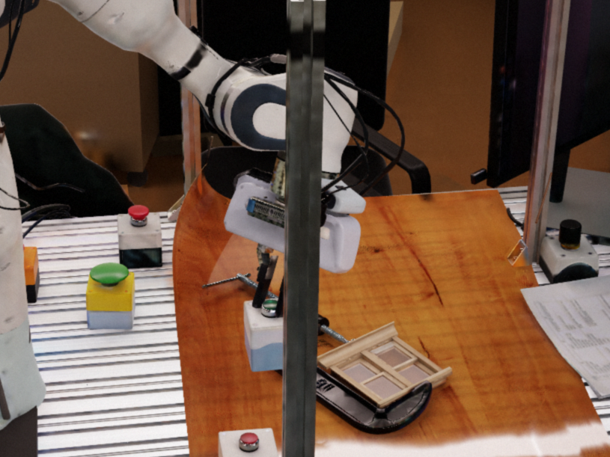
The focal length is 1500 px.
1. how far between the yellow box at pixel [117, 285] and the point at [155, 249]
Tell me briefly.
approx 0.17 metres
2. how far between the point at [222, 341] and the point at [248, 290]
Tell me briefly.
approx 0.15 metres
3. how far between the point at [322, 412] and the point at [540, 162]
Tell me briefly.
approx 0.59 metres
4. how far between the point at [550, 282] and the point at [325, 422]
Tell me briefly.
approx 0.54 metres
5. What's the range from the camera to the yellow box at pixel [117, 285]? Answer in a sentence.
The camera is 2.36 metres from the yellow box at pixel [117, 285].
